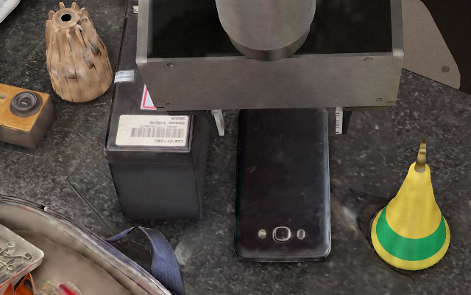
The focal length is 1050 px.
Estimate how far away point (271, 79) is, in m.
0.598
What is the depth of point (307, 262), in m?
0.816
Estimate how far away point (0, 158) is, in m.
0.893
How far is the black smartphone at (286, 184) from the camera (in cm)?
84.9
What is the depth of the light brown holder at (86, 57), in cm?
92.6
